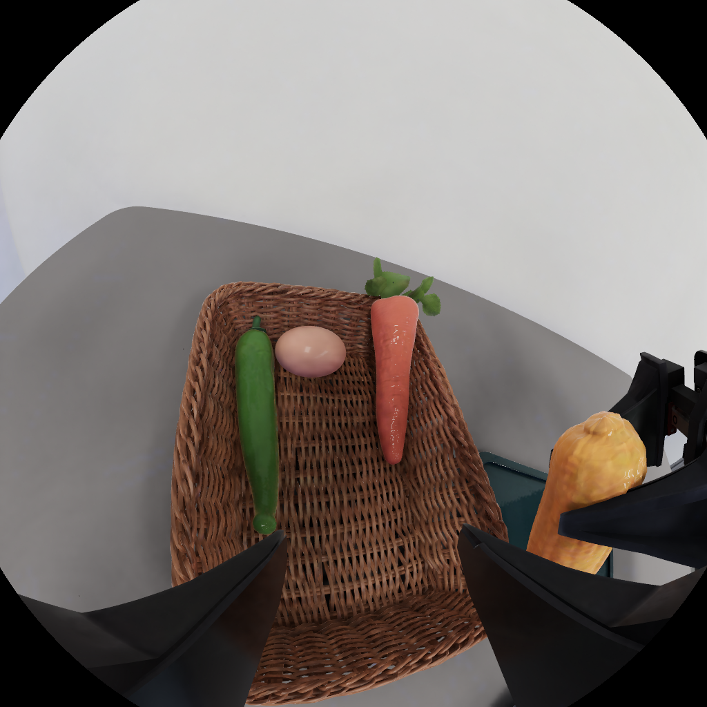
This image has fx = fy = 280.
Question: Give me the depth of the pink egg located at (306, 343). Roughly is fine.
Answer: About 0.22 metres.

Question: Tell me if the green vegetable located at (250, 409) is farther away than the carrot located at (402, 317). Reply YES or NO.
Answer: NO.

Question: Pixel (221, 478) further away than pixel (506, 456)? Reply YES or NO.
Answer: NO.

